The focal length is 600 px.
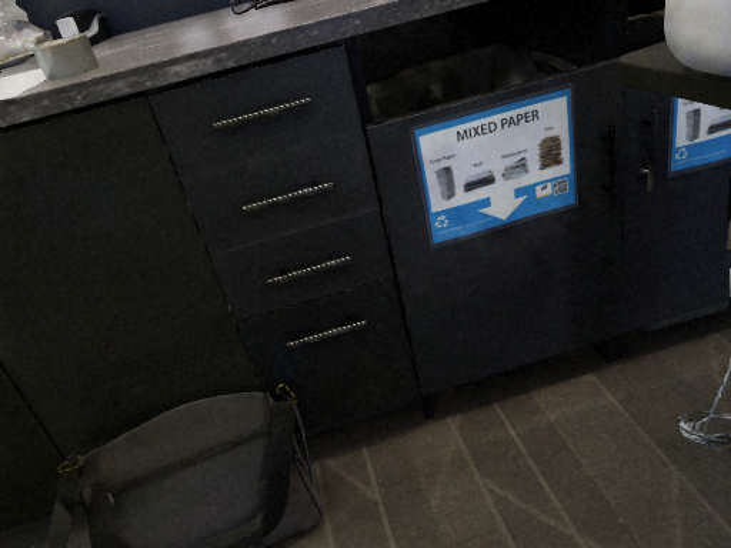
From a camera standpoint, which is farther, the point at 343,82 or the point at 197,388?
the point at 197,388

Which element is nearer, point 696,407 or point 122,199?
point 122,199

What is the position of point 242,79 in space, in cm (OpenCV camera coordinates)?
(-18.7, -29.5, 90.9)

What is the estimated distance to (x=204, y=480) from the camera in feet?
3.508

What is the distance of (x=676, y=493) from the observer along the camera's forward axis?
106.0 centimetres

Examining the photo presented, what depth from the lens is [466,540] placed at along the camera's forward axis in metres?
1.067

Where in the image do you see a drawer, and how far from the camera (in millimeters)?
(319, 360), 1182 millimeters

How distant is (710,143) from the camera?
3.696ft

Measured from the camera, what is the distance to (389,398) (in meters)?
1.263

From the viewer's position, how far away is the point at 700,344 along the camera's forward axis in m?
1.364

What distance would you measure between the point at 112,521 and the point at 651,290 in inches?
45.00

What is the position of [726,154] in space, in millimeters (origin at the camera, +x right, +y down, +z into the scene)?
(688, -228, 1146)

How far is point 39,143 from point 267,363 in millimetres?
542

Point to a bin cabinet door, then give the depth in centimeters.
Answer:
[538,259], 117.3 centimeters

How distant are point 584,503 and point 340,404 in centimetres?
49.6

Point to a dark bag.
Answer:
[202, 484]

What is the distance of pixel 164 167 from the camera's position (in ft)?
3.104

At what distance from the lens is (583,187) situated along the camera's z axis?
44.02 inches

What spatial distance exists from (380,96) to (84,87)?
68.9 centimetres

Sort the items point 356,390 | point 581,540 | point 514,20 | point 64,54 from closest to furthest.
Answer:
point 64,54
point 581,540
point 356,390
point 514,20
